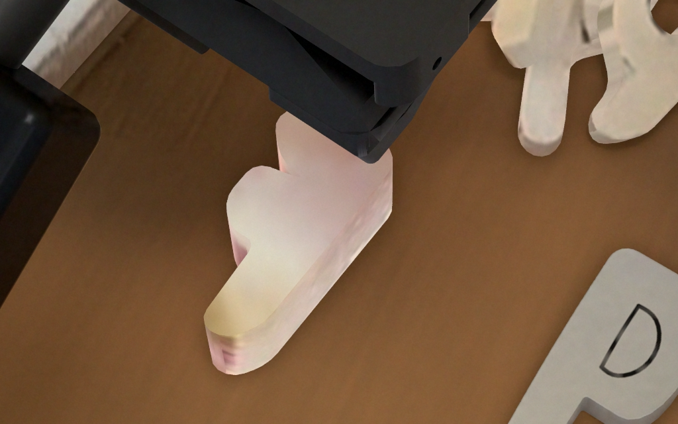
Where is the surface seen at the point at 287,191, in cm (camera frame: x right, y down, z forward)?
(-1.1, -0.5, 46.3)

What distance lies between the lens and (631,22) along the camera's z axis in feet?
1.60

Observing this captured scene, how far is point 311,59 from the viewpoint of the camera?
13.18 inches

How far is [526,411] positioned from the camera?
45.5 cm

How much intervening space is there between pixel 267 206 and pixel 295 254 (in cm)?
1.3

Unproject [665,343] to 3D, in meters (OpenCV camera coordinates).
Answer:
(0.073, 0.029, 0.461)

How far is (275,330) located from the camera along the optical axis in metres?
0.46

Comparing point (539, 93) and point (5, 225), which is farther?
point (539, 93)

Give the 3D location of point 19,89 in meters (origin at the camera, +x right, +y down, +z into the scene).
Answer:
(-0.046, -0.017, 0.296)

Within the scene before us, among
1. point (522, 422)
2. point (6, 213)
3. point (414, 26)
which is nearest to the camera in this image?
point (6, 213)

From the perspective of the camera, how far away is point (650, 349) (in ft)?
1.51

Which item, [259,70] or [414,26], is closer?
[414,26]

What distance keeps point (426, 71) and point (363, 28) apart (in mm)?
12

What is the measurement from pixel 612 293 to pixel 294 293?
7.2 centimetres

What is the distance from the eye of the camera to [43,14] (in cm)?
30.6

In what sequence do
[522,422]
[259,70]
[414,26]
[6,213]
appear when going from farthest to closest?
[522,422] → [259,70] → [414,26] → [6,213]

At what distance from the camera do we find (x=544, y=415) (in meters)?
0.45

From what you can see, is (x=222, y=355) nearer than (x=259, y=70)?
No

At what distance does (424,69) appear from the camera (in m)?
0.32

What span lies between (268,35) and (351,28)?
0.080ft

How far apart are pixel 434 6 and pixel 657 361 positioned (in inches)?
6.45

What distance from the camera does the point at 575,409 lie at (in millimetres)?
455

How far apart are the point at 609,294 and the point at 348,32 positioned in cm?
16.6
